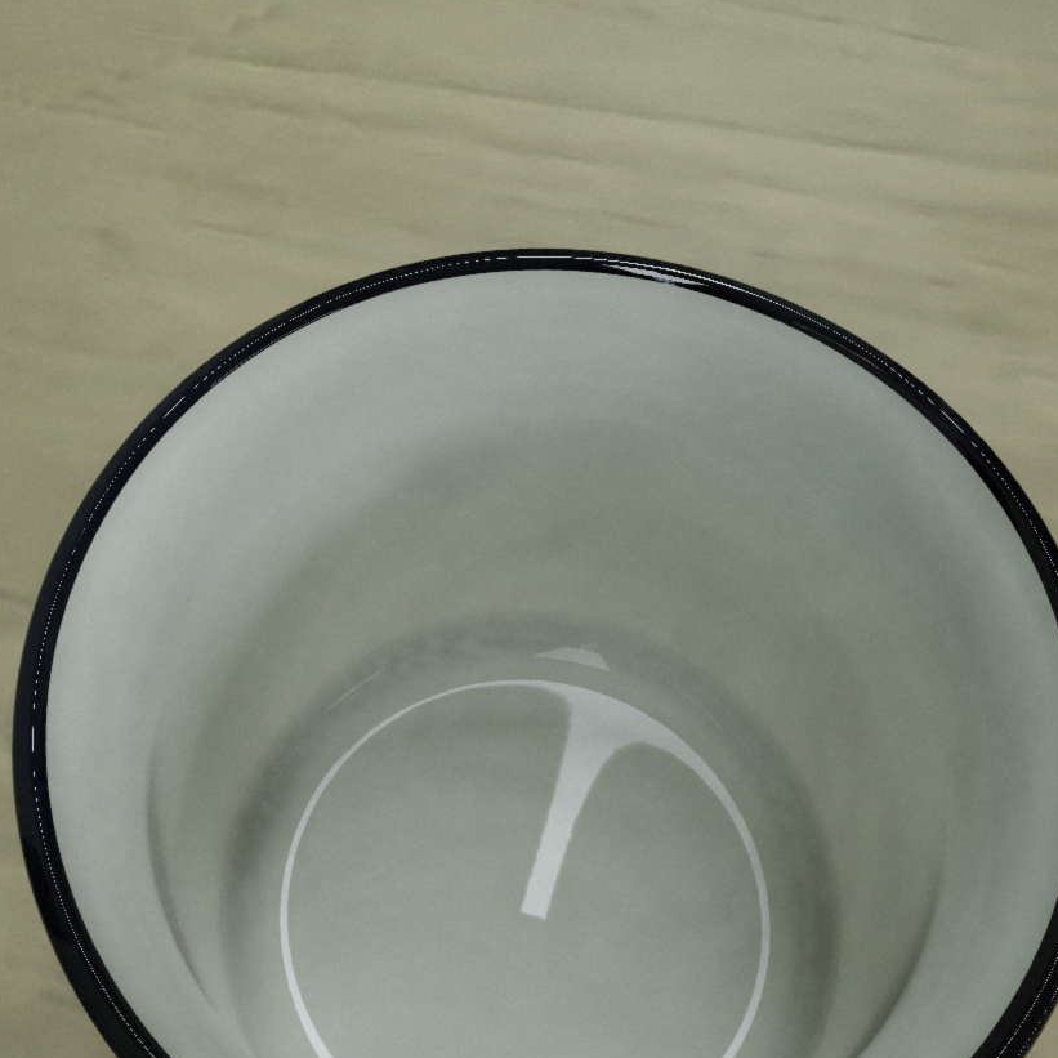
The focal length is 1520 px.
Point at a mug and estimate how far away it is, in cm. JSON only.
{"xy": [370, 835], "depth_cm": 20.4}
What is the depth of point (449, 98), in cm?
28.6
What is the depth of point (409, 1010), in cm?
19.3
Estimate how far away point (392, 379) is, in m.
0.16
